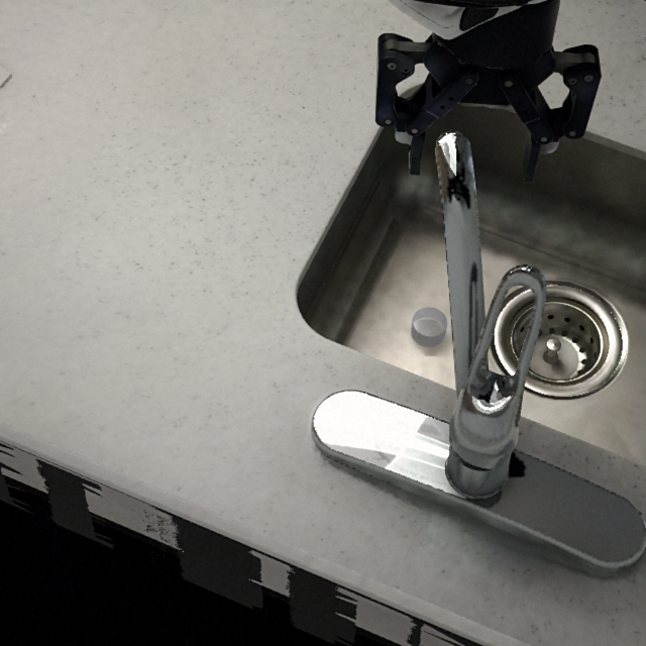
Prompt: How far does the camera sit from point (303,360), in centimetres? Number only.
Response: 132

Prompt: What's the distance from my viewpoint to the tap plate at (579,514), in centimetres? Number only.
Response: 124

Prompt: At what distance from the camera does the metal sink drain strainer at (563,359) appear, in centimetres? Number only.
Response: 153

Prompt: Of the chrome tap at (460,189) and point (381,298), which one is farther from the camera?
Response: point (381,298)

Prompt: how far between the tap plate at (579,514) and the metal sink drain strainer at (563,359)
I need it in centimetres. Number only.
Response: 31

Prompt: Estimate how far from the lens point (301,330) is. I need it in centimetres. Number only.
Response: 133

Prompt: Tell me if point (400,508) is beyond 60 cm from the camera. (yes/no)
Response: Yes

